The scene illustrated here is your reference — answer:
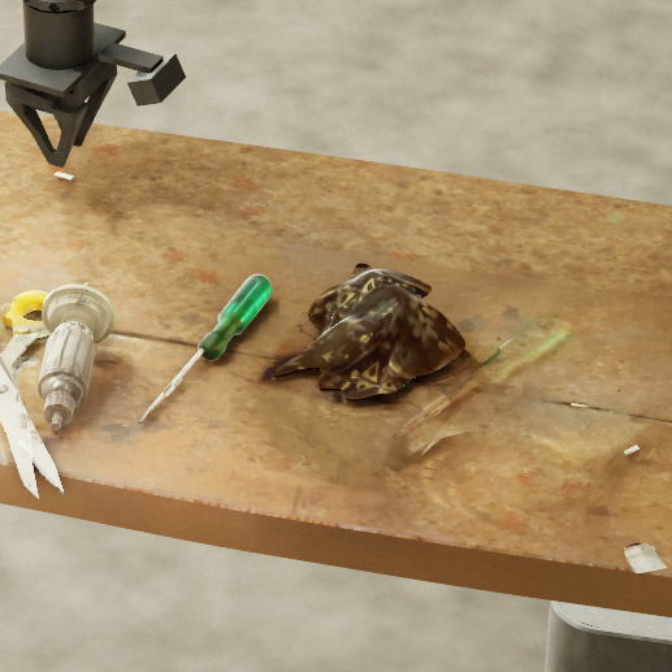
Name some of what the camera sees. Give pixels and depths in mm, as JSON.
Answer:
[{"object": "green handled screwdriver", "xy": [233, 311], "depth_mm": 2924}, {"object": "dark patterned rag", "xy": [419, 338], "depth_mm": 2895}, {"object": "motor", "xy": [69, 352], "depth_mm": 2839}]

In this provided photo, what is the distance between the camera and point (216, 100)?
4.626 meters

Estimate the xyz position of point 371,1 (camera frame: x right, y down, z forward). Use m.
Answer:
(0.045, -0.430, 4.819)

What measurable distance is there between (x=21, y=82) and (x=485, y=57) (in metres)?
1.783

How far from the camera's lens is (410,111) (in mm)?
4616

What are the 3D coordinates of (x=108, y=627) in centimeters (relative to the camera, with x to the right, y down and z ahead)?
(-23.3, 29.8, 383.3)

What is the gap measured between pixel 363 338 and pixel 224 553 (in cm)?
107.0

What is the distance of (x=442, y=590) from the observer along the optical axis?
389.0cm

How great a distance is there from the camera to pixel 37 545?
393.5cm

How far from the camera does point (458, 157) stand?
453.5 cm

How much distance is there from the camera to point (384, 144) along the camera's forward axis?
179.31 inches

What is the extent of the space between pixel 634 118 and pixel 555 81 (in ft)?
0.409

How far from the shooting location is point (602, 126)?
180.92 inches

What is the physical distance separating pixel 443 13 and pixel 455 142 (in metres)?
0.296

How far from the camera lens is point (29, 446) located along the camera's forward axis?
279.6 cm
